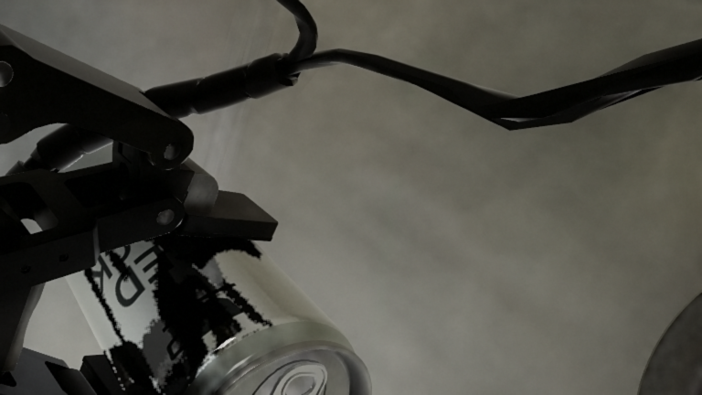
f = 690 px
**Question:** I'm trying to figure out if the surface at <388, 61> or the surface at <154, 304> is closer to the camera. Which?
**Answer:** surface at <388, 61>

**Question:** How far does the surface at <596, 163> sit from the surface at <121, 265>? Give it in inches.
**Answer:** 5.7

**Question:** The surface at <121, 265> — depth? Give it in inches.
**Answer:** 7.9

